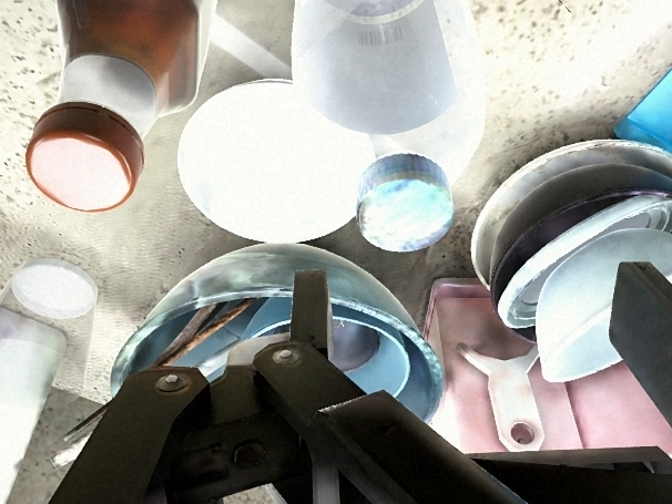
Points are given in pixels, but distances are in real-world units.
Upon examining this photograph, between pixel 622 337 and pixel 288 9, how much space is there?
0.349 m

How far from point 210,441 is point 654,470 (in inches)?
2.69

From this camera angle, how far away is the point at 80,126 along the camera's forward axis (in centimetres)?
25.3

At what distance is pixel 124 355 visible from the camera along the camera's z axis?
19.85 inches

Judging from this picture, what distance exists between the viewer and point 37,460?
0.664m

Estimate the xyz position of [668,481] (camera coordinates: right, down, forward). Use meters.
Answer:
(0.045, 0.031, 0.091)

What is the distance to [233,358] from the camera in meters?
0.128

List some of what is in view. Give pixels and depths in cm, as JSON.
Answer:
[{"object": "peeler", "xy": [515, 413], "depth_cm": 52.2}, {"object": "round lid", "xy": [641, 208], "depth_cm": 44.6}, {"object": "clear drinking glass", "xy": [4, 351], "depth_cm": 59.0}]

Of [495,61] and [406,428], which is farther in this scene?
[495,61]

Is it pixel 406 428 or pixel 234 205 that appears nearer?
pixel 406 428

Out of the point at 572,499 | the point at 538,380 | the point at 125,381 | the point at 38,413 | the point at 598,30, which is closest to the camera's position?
the point at 572,499

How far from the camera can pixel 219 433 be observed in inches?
4.40

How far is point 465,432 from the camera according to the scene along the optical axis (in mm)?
520

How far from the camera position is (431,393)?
1.823ft

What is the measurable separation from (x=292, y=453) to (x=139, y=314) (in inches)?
21.81

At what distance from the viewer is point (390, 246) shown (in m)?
0.240

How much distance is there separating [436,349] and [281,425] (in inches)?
19.96

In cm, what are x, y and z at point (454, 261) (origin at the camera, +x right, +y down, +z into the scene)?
(10.3, 0.9, 60.3)
